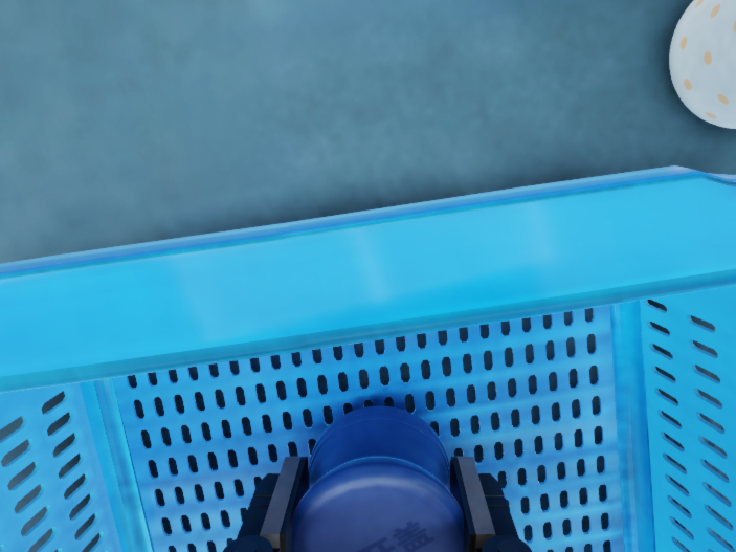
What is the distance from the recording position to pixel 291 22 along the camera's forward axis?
0.560 feet

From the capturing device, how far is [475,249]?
0.269ft

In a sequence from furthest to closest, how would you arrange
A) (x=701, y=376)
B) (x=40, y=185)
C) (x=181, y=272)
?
1. (x=40, y=185)
2. (x=701, y=376)
3. (x=181, y=272)

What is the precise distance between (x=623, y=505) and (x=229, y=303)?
190 millimetres

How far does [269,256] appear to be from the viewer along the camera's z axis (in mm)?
83

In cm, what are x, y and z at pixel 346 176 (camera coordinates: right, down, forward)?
(-0.7, -3.5, 18.3)

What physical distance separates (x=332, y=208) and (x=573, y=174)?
85mm

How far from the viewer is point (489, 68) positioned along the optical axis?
17.3 cm

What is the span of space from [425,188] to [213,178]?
0.241 ft

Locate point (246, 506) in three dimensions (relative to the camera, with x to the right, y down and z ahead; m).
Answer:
(-0.045, 0.086, 0.209)

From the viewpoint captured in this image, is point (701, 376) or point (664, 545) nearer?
point (701, 376)

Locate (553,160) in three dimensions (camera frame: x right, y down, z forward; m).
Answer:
(0.064, -0.040, 0.180)

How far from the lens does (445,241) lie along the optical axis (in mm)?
82

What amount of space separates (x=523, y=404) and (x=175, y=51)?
173 mm

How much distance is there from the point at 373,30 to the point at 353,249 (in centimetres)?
11.7

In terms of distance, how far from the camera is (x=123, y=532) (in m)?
0.21

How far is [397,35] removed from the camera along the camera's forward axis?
0.561 ft

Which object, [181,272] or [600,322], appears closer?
[181,272]

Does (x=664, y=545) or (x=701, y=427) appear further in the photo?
(x=664, y=545)

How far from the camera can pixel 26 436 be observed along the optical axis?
172mm

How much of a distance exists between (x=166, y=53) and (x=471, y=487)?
0.17 metres

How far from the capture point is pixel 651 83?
173 millimetres

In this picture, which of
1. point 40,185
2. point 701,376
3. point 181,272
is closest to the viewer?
point 181,272
